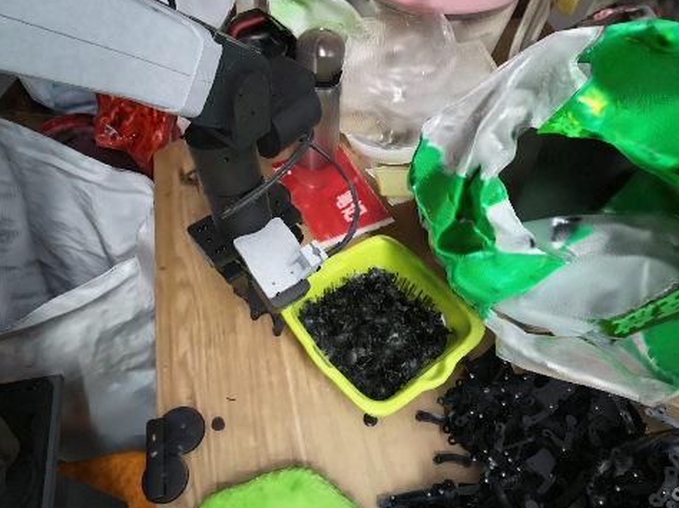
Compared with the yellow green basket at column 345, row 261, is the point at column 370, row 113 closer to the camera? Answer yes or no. no
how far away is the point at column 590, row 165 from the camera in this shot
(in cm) 57
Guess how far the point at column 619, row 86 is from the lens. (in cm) 34
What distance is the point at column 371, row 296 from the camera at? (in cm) 54
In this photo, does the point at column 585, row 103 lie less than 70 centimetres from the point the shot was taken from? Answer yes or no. yes
